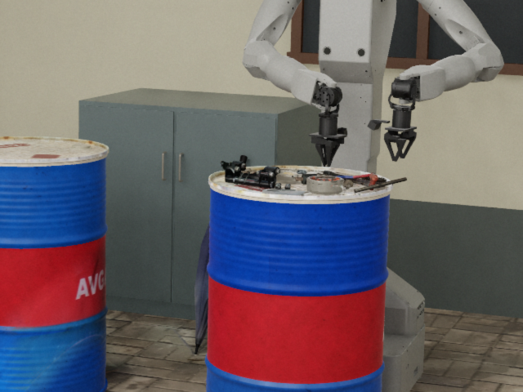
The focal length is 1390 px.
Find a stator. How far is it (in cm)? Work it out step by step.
Location: (333, 187)
Edge pixels: (306, 184), (343, 184)
Apparent size = 343 - 306 = 37 px
Real size ~ 11.3 cm
Distance from the camera = focal length * real size / apparent size = 1390 * 11.3 / 37 = 424.5 cm
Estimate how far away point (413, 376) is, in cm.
506.4
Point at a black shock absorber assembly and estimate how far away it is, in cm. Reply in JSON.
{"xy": [233, 172], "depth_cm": 441.3}
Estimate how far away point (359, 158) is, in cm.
483.4
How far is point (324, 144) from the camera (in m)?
4.293
